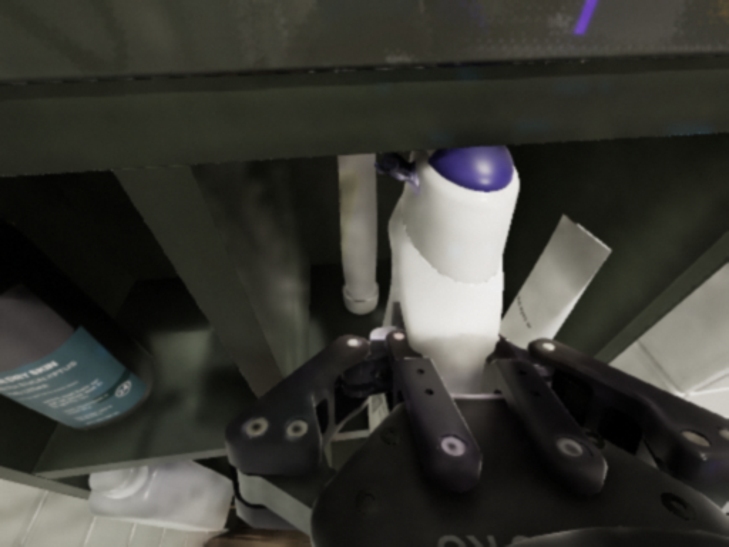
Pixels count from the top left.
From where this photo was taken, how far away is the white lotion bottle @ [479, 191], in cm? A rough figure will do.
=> 8 centimeters.
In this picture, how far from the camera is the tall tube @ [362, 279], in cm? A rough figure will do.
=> 29 centimeters.
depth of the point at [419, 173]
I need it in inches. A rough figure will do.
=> 4 inches.
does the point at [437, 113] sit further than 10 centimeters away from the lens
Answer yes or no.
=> No.
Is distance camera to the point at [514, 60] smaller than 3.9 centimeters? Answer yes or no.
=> No.
